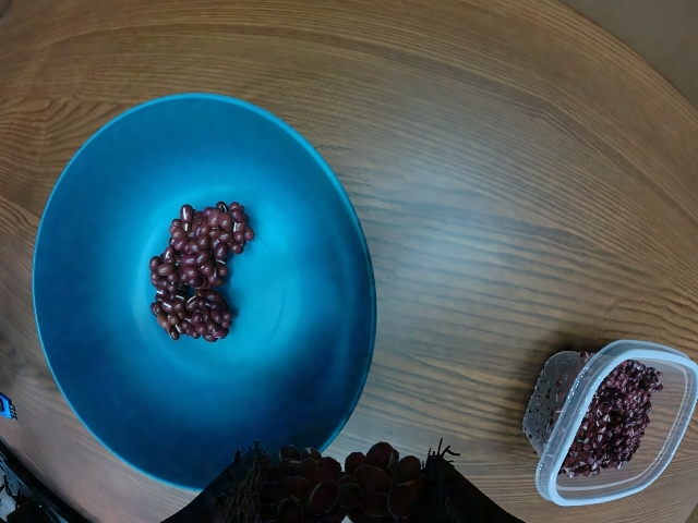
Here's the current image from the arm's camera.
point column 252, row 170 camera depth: 15 cm
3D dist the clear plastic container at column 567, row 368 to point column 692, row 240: 25 cm
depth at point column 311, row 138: 21 cm
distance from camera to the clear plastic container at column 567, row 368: 17 cm
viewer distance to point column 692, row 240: 20 cm
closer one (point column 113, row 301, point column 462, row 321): Point column 113, row 301
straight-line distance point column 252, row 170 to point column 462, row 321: 16 cm
